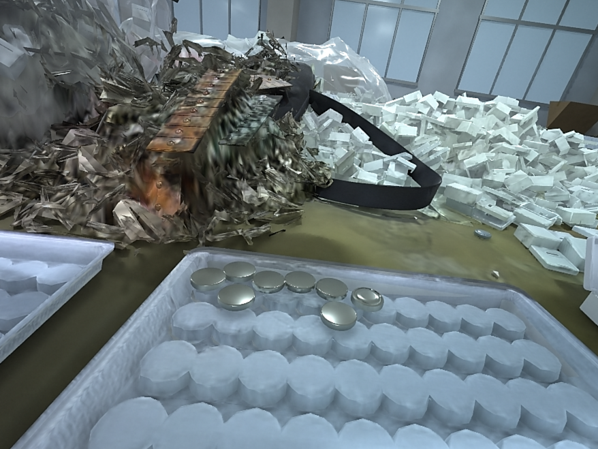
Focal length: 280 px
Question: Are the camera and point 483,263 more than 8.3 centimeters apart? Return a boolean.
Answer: True

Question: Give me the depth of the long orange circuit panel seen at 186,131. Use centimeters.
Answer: 14.1 centimeters.

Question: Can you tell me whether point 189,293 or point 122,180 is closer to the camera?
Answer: Point 189,293.

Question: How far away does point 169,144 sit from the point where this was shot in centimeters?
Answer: 13.3 centimeters.

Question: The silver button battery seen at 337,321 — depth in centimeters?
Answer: 8.2 centimeters.

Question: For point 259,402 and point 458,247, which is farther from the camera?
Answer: Point 458,247.

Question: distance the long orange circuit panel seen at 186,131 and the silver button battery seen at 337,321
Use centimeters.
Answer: 11.4 centimeters.

